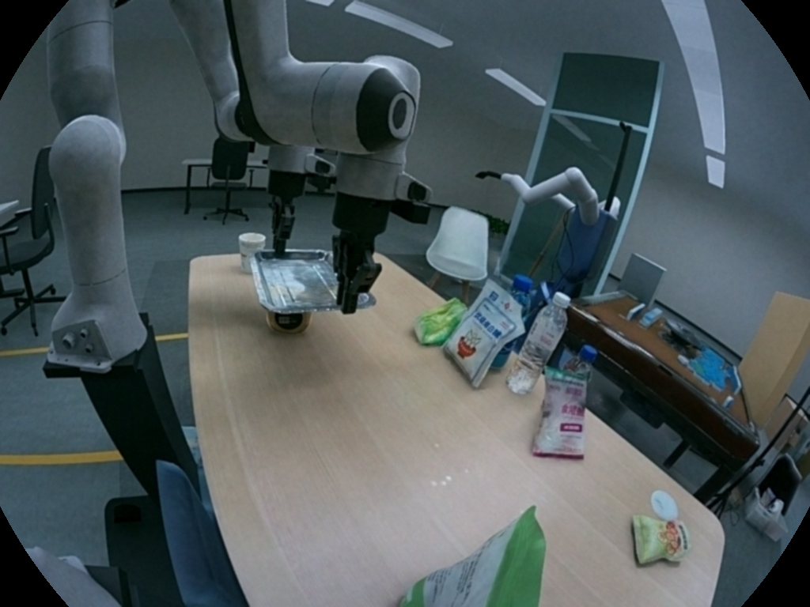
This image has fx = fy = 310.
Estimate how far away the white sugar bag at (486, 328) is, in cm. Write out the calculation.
True span: about 17.3 cm
Endpoints: (457, 363), (512, 298)
Span in pixels = sqrt((512 - 457)^2 + (363 - 298)^2) = 85 px
Depth = focal length * true span / span in pixels = 310 * 17.3 / 85 = 63.1 cm
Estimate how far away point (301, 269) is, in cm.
58.5
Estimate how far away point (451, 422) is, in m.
0.489
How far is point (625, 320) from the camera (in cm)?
113.5
